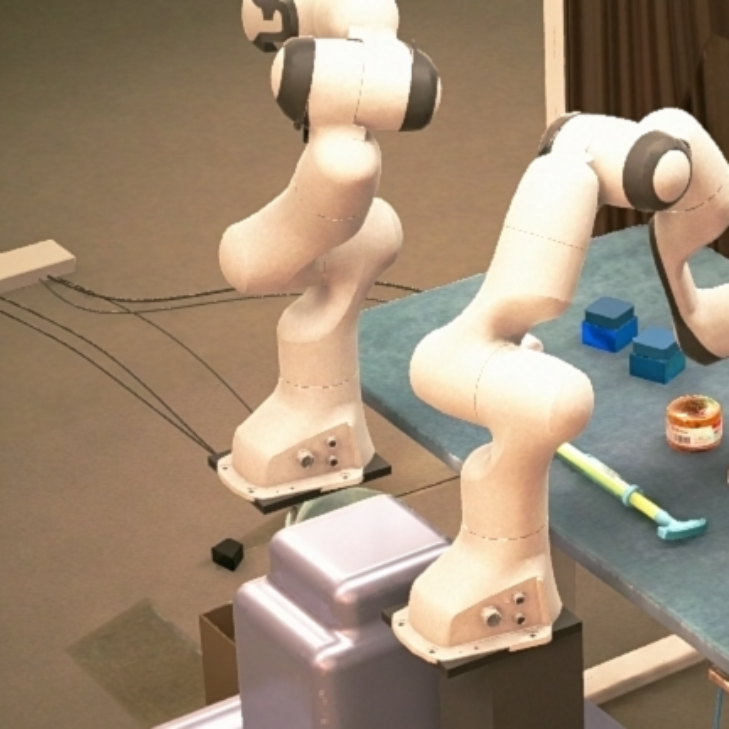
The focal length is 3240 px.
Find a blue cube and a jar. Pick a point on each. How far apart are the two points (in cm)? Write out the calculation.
Blue cube: at (604, 314), depth ~ 489.1 cm
Jar: at (691, 434), depth ~ 460.9 cm
Gap in the image plane ~ 21.5 cm
Depth gap = 489.1 - 460.9 = 28.2 cm
Straight-line distance = sqrt(gap in the image plane**2 + depth gap**2) = sqrt(21.5**2 + 28.2**2) = 35.5 cm
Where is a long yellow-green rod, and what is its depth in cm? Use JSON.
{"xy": [670, 529], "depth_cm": 439.8}
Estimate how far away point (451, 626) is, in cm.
413.2
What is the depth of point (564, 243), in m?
4.068
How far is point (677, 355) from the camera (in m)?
4.824
